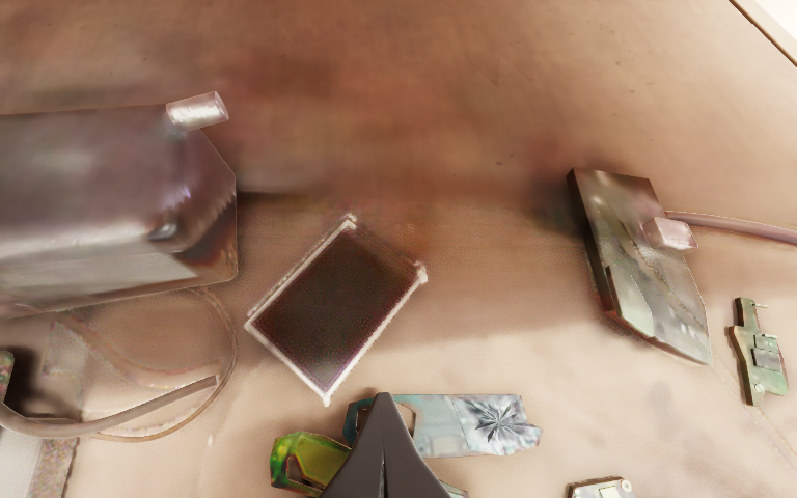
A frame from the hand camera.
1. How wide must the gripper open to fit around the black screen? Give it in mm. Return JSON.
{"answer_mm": 58}
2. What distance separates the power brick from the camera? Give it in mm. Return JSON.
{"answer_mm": 96}
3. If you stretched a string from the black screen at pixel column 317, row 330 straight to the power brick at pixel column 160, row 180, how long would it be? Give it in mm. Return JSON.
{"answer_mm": 70}
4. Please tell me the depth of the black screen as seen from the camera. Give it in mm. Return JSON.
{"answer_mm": 115}
